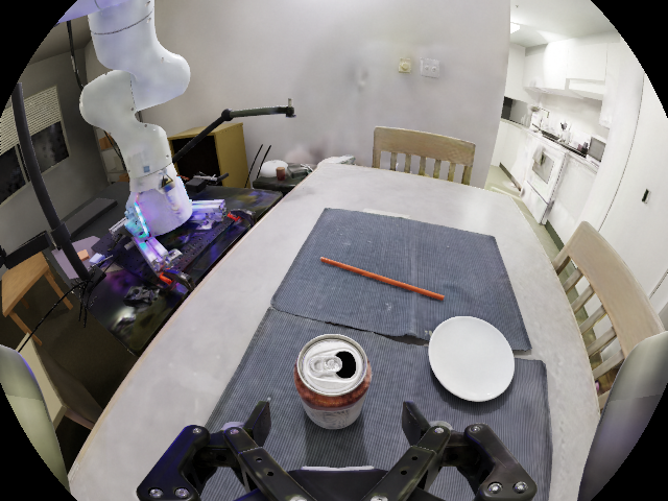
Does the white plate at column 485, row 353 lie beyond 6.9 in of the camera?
Yes
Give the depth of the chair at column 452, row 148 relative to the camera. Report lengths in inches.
32.9 in
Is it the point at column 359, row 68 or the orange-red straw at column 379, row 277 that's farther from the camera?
The point at column 359, row 68
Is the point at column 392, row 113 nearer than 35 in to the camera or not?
No
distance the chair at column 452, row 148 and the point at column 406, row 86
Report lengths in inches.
30.7 in
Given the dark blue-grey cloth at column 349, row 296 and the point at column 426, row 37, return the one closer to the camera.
The dark blue-grey cloth at column 349, row 296
